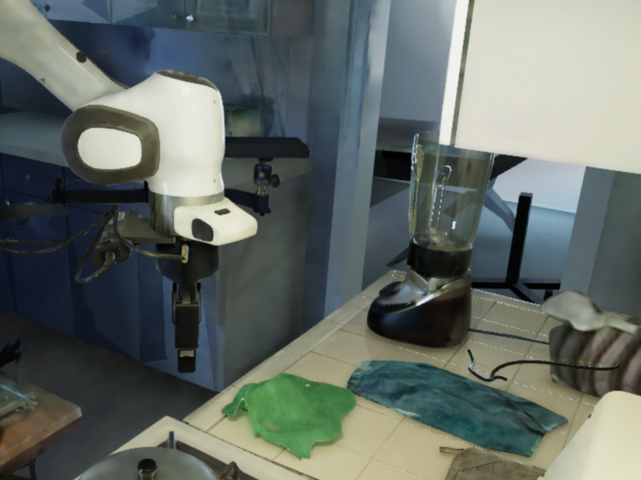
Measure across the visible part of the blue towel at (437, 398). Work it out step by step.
Physical size: about 30.5 cm
Edges: (356, 369), (542, 437)
Size in the image = sqrt((542 - 356)^2 + (437 - 369)^2) = 198 px
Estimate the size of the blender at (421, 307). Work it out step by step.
Physical size: about 18.8 cm
Edges: (369, 307), (471, 308)
Size in the image = sqrt((471 - 369)^2 + (308 - 307)^2) = 102 px
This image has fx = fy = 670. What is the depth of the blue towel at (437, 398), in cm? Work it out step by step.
Depth = focal length * physical size / size in the image = 670 * 30.5 / 198 = 103.2 cm
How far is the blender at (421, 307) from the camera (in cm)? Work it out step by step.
Depth = focal length * physical size / size in the image = 670 * 18.8 / 102 = 123.5 cm
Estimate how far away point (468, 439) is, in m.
0.977
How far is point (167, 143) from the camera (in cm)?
73.1
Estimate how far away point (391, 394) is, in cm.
106.4
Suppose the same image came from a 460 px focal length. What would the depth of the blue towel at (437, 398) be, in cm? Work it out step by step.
Depth = focal length * physical size / size in the image = 460 * 30.5 / 198 = 70.9 cm
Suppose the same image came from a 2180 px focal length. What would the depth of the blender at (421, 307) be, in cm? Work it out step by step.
Depth = focal length * physical size / size in the image = 2180 * 18.8 / 102 = 401.8 cm
